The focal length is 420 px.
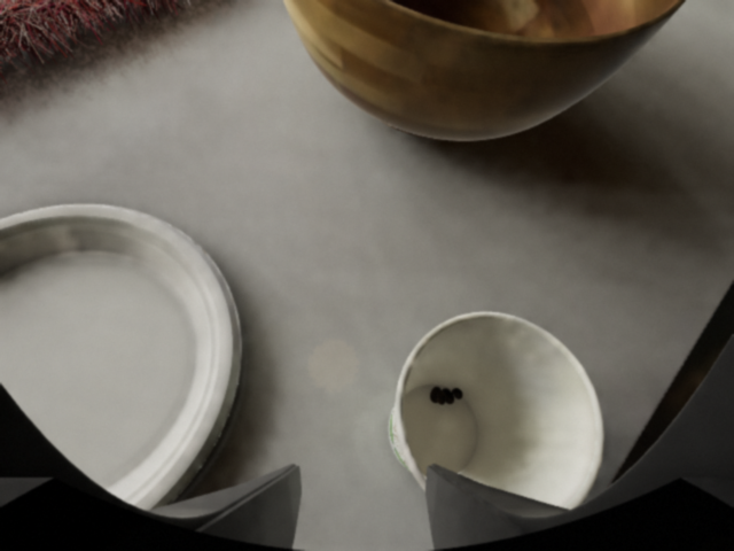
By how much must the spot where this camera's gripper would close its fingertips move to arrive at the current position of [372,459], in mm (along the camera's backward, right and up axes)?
(-141, 4, -57)

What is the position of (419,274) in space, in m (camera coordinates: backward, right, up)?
(-0.322, 0.040, 0.000)

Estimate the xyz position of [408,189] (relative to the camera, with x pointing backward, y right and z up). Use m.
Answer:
(-0.352, 0.035, 0.072)

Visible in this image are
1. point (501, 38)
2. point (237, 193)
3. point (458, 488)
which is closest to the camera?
point (458, 488)

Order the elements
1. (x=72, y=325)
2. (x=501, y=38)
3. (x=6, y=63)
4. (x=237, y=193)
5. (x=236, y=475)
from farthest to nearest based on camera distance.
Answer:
(x=6, y=63)
(x=237, y=193)
(x=72, y=325)
(x=236, y=475)
(x=501, y=38)

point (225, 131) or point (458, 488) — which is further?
point (225, 131)

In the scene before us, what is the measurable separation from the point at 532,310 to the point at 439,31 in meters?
0.206

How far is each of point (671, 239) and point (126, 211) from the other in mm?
439

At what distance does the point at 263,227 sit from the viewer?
323 mm

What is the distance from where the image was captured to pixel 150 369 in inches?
10.66

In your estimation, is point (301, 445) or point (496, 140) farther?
point (496, 140)

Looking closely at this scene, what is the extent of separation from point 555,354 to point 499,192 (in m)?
0.204

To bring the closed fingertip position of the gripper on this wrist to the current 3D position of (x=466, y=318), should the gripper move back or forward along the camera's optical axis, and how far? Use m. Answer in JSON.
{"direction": "forward", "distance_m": 0.063}

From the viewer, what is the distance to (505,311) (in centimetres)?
31.7

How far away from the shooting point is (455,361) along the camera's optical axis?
0.789 feet

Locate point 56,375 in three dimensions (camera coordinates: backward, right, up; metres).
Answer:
(-0.263, -0.196, -0.063)

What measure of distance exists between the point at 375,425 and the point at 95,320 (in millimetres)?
199

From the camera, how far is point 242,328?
29.0cm

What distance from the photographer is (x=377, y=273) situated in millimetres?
318

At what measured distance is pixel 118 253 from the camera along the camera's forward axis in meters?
0.297

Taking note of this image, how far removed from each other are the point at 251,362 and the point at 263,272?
6.6cm

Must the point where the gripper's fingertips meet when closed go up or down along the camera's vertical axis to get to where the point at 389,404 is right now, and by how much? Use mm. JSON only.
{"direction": "down", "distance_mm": 27}

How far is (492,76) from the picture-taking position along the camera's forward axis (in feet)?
0.787

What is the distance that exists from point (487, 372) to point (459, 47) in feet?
0.592

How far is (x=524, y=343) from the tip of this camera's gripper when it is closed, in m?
0.112

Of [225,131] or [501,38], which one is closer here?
[501,38]

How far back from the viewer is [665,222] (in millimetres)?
370
